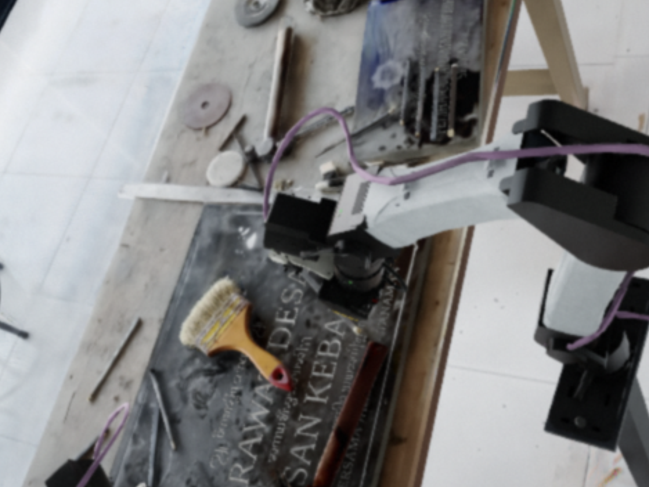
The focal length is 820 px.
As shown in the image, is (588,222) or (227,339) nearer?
(588,222)

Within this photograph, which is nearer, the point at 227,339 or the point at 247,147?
the point at 227,339

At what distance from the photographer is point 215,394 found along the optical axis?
3.803 feet

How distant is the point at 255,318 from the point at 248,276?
0.075m

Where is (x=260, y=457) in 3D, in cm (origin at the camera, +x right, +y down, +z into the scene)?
(-8.4, 28.2, 108.4)

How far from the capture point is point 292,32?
1.453m

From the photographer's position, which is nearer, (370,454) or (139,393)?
(370,454)

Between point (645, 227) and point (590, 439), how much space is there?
39.9cm

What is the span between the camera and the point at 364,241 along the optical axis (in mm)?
772

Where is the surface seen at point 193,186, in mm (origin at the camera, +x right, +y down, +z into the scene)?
(-223, -98, 1393)

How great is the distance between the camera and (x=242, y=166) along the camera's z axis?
53.49 inches

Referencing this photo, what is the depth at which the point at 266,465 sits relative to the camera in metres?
1.075

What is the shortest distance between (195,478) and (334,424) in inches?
8.25

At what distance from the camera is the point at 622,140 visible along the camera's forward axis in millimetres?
624

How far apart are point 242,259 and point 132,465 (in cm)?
33.8

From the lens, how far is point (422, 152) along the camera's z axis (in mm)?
1214

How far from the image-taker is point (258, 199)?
1317 mm
